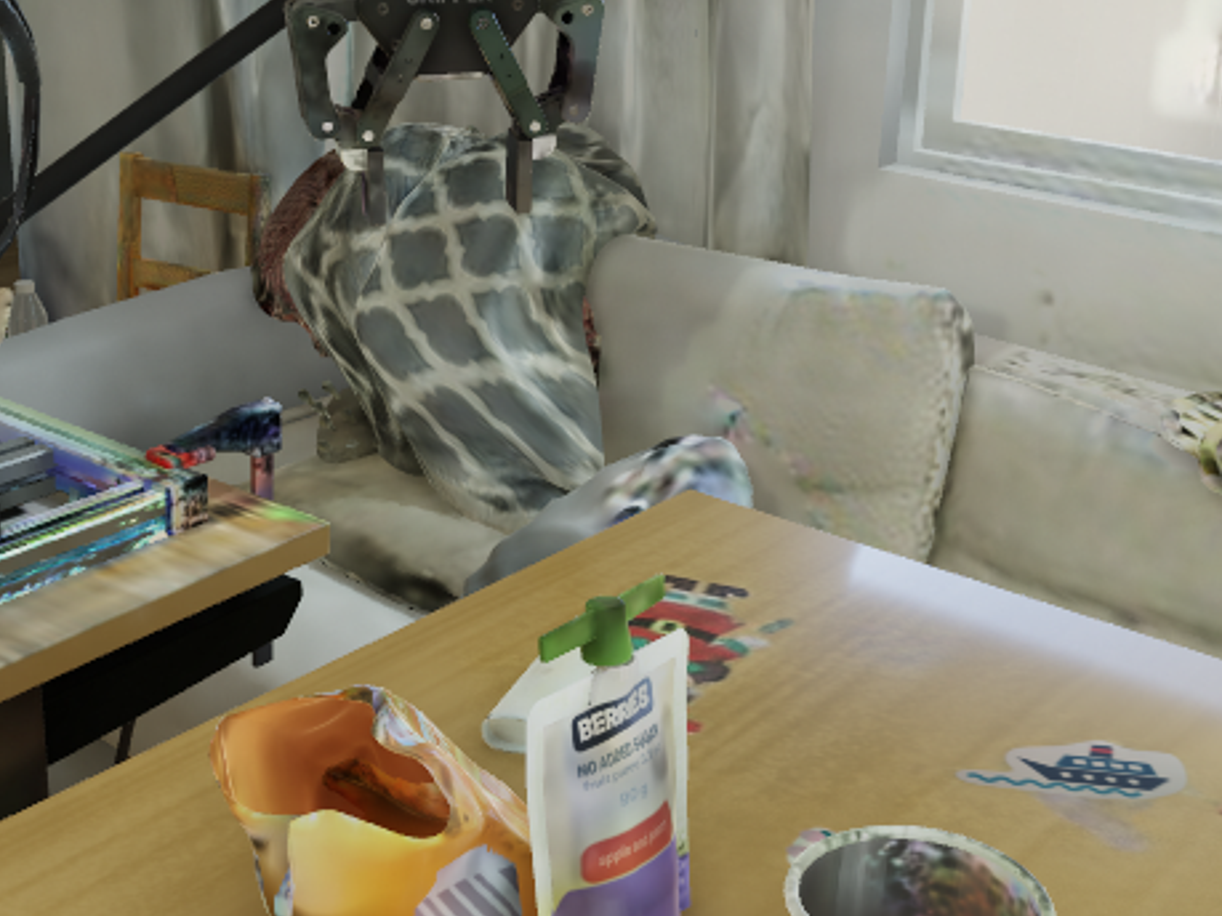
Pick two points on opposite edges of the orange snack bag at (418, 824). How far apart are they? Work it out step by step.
Physical size ≈ 10.0 cm
Opposite edges: (253, 863), (521, 801)
Size in pixels = √((521 − 253)² + (863 − 801)²) = 275 px
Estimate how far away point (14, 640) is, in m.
1.224
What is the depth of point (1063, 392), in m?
2.190
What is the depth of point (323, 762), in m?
0.712
